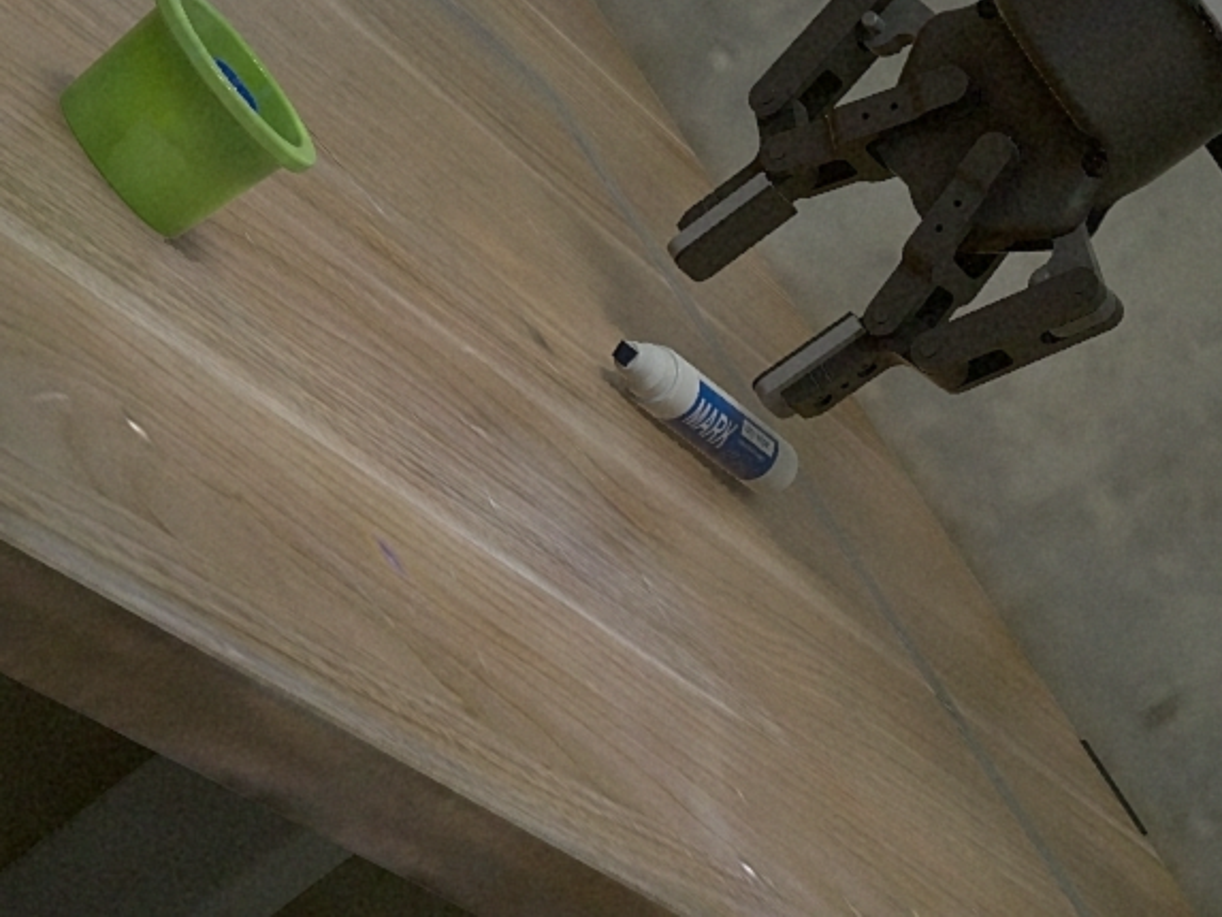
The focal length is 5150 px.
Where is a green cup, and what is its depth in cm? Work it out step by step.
Location: (165, 109)
Edges: (121, 38), (239, 196)
Apparent span = √((239 - 121)² + (196 - 38)²) = 197 px
Real span ≈ 4.2 cm
Depth = focal length × real span / apparent span = 5150 × 4.2 / 197 = 109.8 cm
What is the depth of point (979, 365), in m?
1.508
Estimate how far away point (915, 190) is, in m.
1.513
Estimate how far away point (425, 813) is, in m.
1.024
